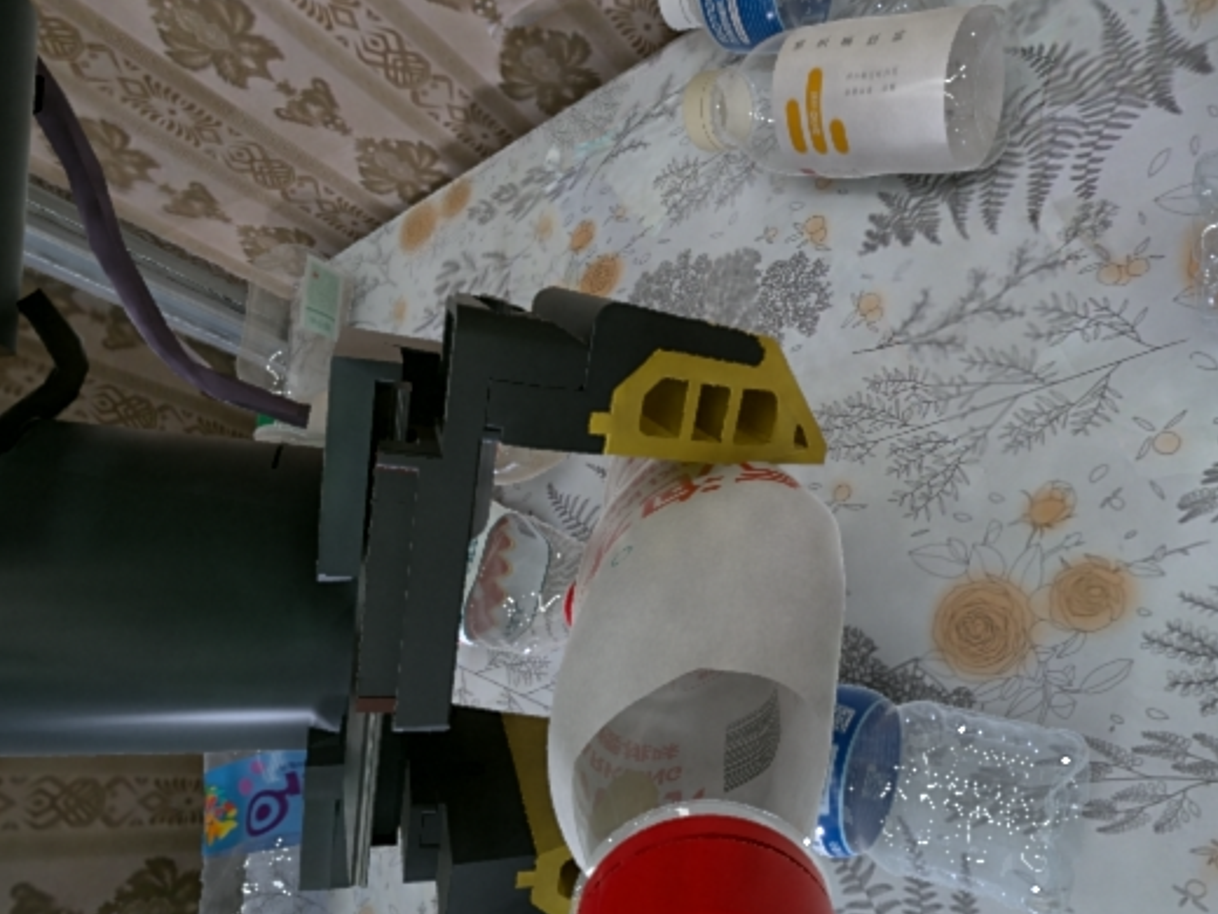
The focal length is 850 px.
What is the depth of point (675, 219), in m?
0.488
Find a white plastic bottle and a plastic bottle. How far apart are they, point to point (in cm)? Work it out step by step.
White plastic bottle: pixel (659, 711), depth ≈ 11.2 cm
Plastic bottle: pixel (968, 835), depth ≈ 27.1 cm
Gap across the image ≈ 11.4 cm
Depth gap = 27.1 - 11.2 = 15.9 cm
Straight-line distance = sqrt(gap across the image^2 + depth gap^2) = sqrt(11.4^2 + 15.9^2) = 19.6 cm
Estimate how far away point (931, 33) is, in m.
0.344
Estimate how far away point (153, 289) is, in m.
0.648
